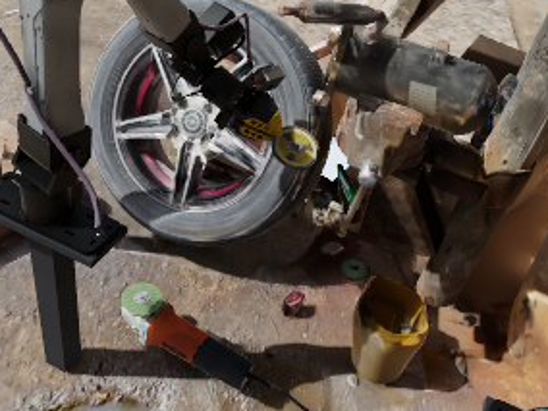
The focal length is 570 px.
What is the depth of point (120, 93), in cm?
119.6
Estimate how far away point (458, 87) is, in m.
0.810
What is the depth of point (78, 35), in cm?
66.7
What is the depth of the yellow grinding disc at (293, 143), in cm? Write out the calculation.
Actual size ≈ 8.1 cm
Opposite edges: (285, 127), (306, 169)
Apparent size = √((306 − 285)² + (169 − 127)²) = 47 px
Depth = focal length × actual size / apparent size = 570 × 8.1 / 47 = 98.2 cm
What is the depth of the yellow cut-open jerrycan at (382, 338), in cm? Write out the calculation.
Actual size ≈ 19.2 cm
Opposite edges: (366, 378), (406, 285)
Apparent size = √((406 − 366)² + (378 − 285)²) = 101 px
Depth = focal length × actual size / apparent size = 570 × 19.2 / 101 = 108.4 cm
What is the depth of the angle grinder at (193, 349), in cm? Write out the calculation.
Actual size ≈ 28.2 cm
Opposite edges: (121, 293), (242, 387)
Apparent size = √((242 − 121)² + (387 − 293)²) = 153 px
Depth = focal length × actual size / apparent size = 570 × 28.2 / 153 = 105.1 cm
